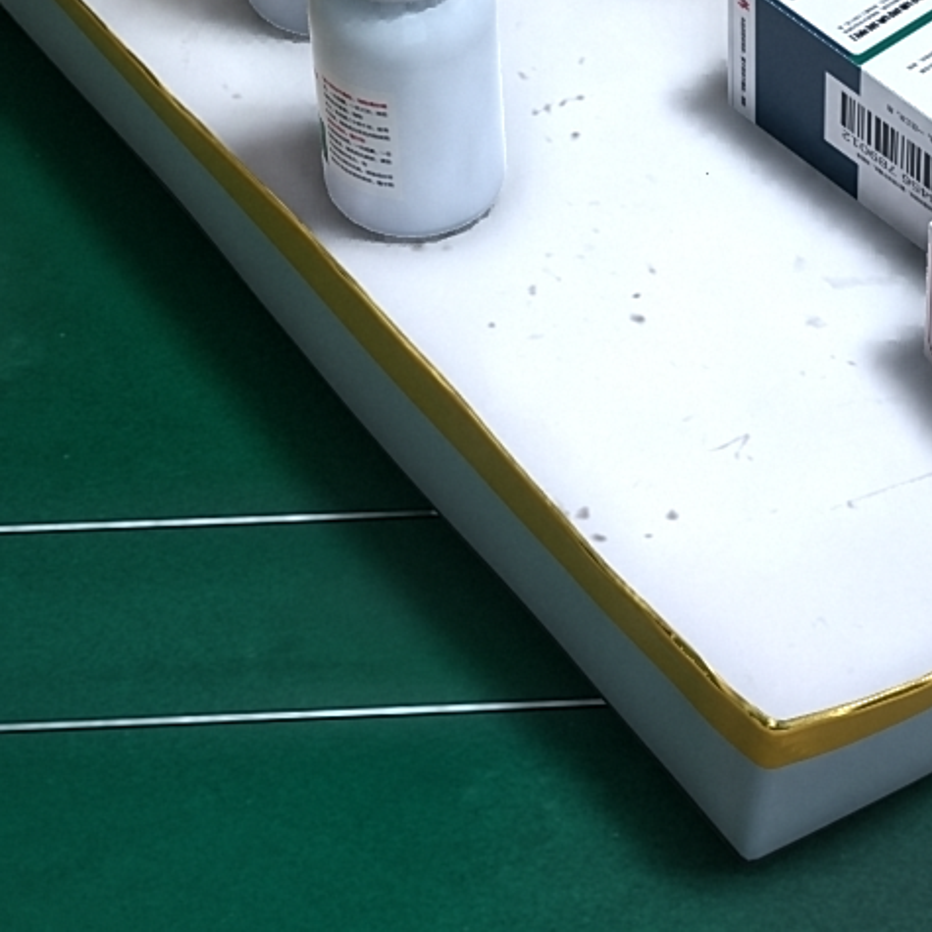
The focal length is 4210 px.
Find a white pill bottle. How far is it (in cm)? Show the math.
Position in the image: (383, 124)
Opposite edges: (318, 104), (502, 91)
Span in pixels = √((502 − 318)² + (104 − 91)²) = 184 px
Physical span ≈ 3.4 cm
Depth = focal length × physical span / span in pixels = 4210 × 3.4 / 184 = 77.8 cm
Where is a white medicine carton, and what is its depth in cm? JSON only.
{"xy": [878, 103], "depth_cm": 78.4}
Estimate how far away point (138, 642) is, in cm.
73.7
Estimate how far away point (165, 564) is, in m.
0.749
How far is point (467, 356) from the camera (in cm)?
78.0
